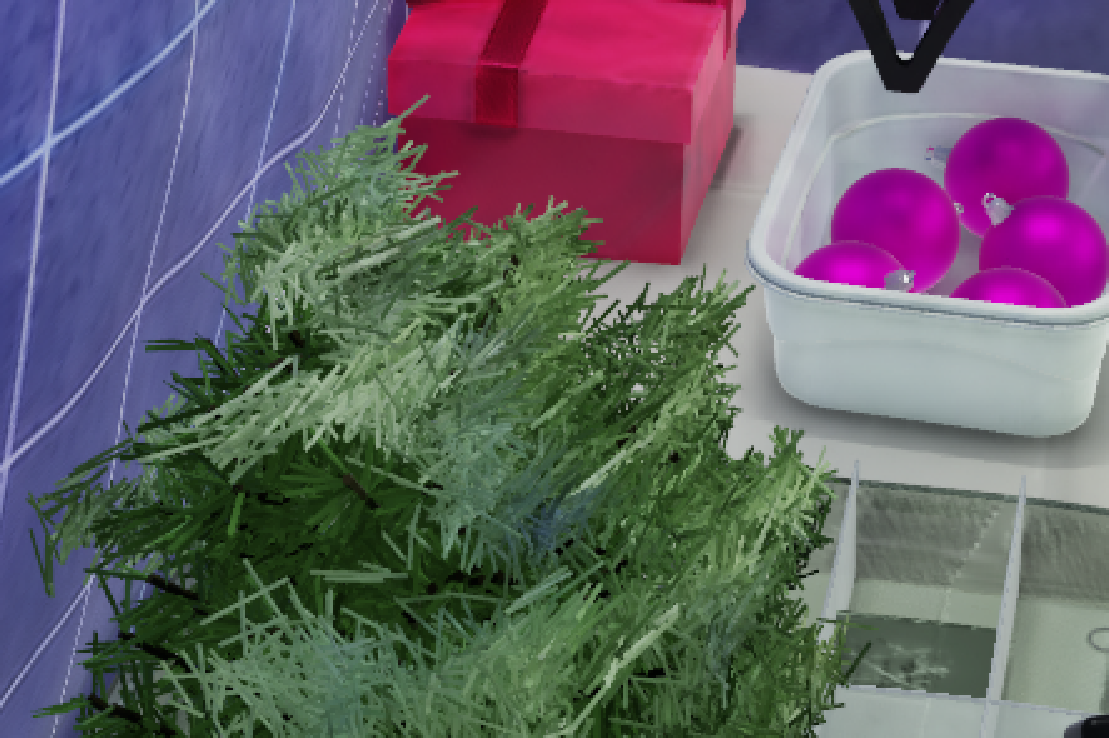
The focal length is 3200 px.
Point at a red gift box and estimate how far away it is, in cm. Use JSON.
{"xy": [614, 58], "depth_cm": 144.1}
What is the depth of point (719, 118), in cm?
153.8
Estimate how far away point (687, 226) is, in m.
1.476
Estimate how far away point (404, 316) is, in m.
0.683
